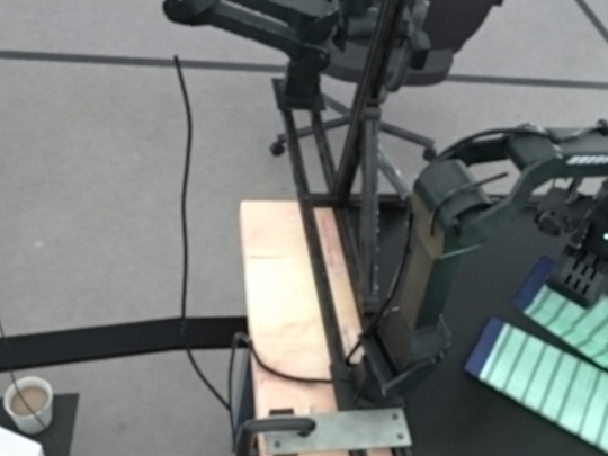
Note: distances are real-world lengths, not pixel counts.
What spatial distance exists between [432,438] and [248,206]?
0.480 metres

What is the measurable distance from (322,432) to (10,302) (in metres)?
1.341

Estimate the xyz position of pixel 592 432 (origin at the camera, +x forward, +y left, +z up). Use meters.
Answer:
(0.942, -0.398, -0.283)

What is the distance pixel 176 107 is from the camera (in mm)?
2586

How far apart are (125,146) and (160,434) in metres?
1.100

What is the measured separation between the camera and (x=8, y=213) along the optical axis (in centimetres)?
210.9

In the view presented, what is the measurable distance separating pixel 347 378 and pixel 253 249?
0.274 m

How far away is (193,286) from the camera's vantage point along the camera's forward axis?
203.1 centimetres

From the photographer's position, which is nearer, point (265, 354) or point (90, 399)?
point (265, 354)

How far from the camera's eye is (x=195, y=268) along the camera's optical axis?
2.078m

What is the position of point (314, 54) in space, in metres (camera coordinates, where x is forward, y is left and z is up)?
(1.226, -0.018, 0.316)

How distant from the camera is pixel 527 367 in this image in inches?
39.31

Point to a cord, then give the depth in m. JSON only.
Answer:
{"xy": [190, 126], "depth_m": 0.899}

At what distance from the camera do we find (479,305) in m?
1.070

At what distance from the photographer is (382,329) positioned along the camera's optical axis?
0.853 meters

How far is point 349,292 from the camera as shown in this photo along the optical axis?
1.055m

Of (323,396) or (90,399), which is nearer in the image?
(323,396)
